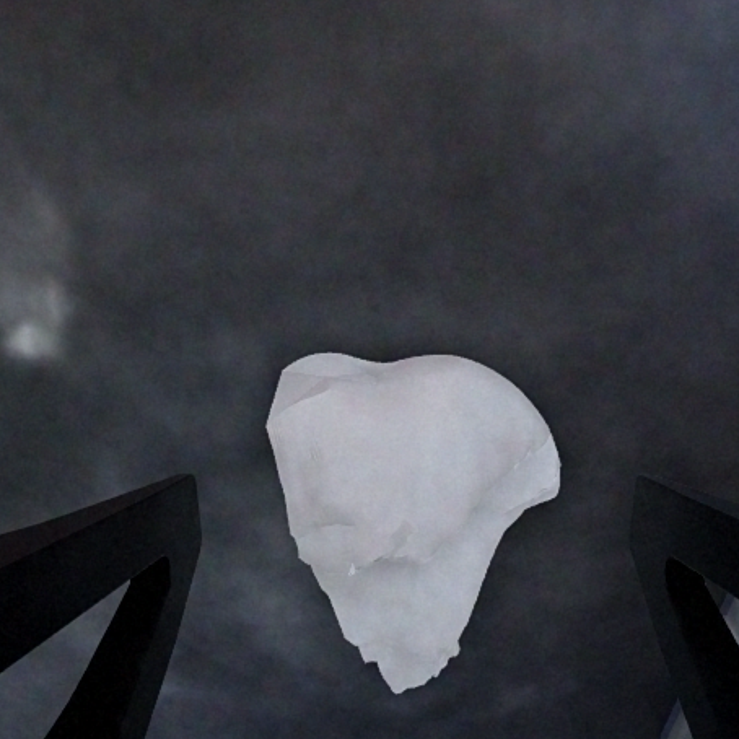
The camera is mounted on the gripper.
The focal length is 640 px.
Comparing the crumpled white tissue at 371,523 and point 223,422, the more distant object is point 223,422.
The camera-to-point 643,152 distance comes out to 9.3 centimeters.
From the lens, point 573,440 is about 12.4 centimeters away.
